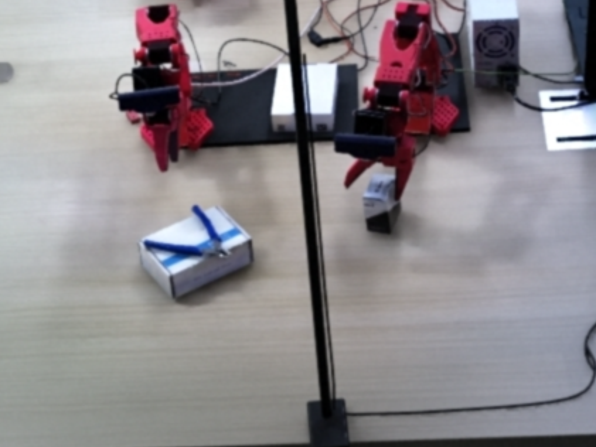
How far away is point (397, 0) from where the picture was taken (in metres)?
3.271

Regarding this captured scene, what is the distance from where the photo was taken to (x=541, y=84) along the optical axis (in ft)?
10.050

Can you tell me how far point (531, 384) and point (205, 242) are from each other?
514 millimetres

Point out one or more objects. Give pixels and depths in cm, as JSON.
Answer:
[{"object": "blue handled pliers", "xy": [190, 252], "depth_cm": 273.1}, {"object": "small box", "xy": [381, 187], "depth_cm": 279.5}]

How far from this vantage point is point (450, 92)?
3049 mm

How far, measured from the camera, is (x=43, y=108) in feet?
10.196

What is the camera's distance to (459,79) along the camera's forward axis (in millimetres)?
3073

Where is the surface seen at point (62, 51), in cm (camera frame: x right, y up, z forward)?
(-38.7, 28.3, 322.5)

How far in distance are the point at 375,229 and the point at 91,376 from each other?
1.552 feet

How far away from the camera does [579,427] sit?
249.3cm

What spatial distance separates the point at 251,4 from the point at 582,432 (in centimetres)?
111.7

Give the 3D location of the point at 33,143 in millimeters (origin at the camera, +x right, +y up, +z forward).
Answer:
(-410, 124, 3038)

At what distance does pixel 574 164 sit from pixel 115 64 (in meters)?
0.783

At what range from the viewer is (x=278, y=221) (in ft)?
9.357

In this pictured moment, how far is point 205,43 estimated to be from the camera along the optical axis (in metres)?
3.215
